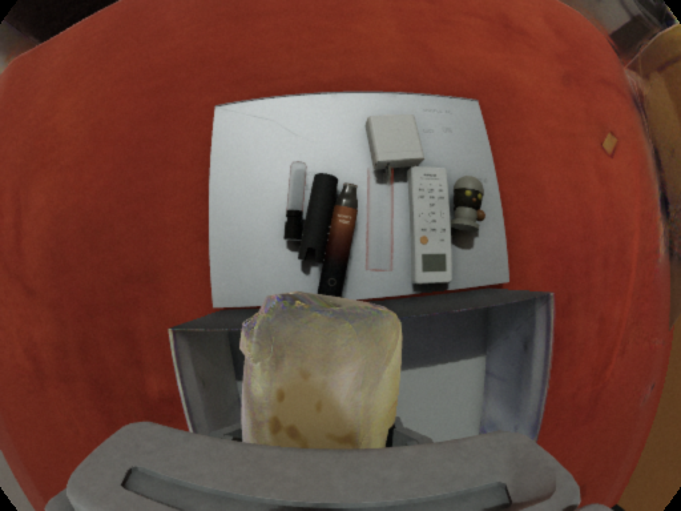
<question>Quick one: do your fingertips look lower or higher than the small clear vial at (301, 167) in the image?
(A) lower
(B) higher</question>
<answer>A</answer>
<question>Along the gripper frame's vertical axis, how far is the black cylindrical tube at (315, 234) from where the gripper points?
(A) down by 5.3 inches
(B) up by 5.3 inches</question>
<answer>B</answer>
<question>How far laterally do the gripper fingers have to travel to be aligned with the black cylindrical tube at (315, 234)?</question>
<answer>Left by 0.5 inches</answer>
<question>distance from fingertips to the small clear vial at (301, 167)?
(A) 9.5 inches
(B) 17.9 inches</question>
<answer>A</answer>
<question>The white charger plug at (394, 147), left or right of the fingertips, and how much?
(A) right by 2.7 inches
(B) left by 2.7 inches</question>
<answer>A</answer>
